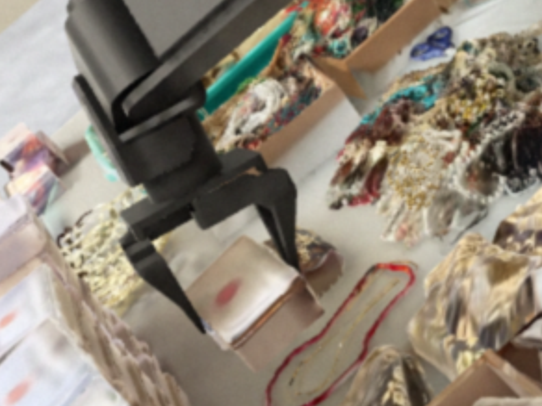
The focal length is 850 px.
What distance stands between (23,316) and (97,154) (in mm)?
779

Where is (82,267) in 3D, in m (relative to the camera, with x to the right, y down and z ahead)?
(-0.272, 0.094, 1.218)

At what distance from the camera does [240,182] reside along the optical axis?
578 millimetres

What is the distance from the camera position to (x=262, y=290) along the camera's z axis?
584mm

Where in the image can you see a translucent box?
[257,310]

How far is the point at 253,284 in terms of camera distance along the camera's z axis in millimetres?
597

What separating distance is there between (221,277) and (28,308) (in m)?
0.141

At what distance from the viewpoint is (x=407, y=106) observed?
0.937 m

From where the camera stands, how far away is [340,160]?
101.6 cm

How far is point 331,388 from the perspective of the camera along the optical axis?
71.8 cm

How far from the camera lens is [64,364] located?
48.7 cm

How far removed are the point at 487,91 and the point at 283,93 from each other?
1.098ft

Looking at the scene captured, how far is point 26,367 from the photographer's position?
51.4 cm

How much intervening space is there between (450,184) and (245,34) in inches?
14.29

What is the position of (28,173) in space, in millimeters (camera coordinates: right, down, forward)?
(-476, -58, 1662)

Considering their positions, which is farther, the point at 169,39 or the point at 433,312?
the point at 433,312

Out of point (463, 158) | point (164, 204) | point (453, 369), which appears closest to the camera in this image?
point (164, 204)

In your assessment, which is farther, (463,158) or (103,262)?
(103,262)
